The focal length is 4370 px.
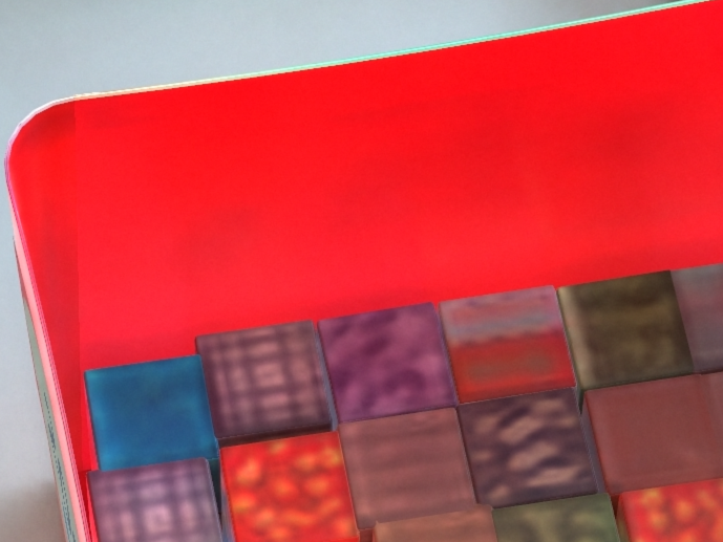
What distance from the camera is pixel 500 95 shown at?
0.693 meters

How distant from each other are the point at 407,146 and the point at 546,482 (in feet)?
0.202

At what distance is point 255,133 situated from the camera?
689 mm

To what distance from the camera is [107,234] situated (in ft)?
2.313

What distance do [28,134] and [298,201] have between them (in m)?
0.054

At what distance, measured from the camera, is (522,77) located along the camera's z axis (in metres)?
0.690

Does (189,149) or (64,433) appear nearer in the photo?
(64,433)

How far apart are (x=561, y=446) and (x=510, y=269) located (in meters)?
0.035

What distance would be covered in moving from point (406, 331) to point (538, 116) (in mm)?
50

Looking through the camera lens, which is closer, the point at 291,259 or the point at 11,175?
the point at 11,175

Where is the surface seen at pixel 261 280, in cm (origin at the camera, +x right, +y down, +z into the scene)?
(-1.7, 0.2, 72.5)

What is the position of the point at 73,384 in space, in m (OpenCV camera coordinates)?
(-0.049, 0.019, 0.740)

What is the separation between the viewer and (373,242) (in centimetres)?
72.2

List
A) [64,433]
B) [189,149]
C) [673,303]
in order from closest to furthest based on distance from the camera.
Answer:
[64,433], [189,149], [673,303]

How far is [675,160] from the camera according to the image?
72.0 centimetres

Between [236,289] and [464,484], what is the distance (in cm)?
5.0

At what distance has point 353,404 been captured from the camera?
72.3cm

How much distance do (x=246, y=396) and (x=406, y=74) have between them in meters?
0.071

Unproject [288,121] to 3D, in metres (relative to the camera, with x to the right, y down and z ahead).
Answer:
(-0.012, -0.024, 0.687)

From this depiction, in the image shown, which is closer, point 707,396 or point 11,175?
point 11,175

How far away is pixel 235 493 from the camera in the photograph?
71.5cm

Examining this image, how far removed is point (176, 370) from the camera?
2.382 feet

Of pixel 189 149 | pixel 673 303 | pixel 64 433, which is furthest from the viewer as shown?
pixel 673 303
